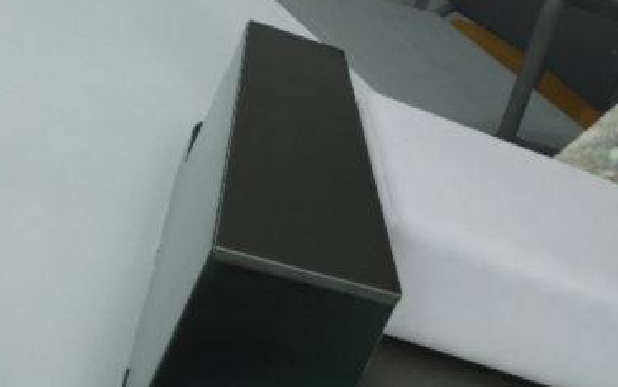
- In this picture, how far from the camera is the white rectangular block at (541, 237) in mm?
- approximately 99 millimeters
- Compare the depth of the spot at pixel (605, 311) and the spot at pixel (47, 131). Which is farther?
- the spot at pixel (47, 131)
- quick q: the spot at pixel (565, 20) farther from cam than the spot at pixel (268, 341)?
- yes
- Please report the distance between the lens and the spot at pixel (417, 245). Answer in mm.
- approximately 91 millimeters
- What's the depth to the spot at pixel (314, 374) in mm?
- approximately 76 millimeters
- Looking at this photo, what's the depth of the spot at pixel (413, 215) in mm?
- approximately 91 millimeters
